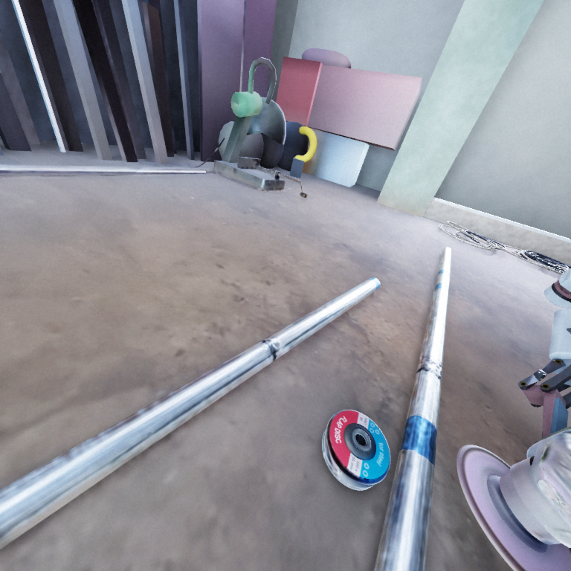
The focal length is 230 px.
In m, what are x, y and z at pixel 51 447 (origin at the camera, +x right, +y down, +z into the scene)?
(-0.274, 0.189, 0.273)

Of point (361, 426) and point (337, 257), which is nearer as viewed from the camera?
point (361, 426)

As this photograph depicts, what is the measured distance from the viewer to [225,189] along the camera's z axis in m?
1.403

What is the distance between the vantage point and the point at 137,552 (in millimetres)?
225

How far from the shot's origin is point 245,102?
4.864ft

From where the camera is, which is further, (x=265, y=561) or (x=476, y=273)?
(x=476, y=273)

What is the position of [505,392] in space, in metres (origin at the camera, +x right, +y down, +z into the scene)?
(0.497, 0.241, 0.527)

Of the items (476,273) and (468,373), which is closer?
(468,373)

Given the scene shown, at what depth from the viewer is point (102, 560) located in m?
0.217

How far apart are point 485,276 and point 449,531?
4.129 feet

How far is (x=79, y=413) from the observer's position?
12.06 inches

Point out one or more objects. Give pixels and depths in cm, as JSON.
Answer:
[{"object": "steel pipe", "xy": [31, 509], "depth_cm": 20.7}]

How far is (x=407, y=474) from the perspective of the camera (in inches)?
11.86

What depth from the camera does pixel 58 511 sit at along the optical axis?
234 millimetres

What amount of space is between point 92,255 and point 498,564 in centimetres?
90.1

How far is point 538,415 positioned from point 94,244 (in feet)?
3.695

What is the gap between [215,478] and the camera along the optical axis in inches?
11.19

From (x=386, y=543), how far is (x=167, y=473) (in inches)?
10.01
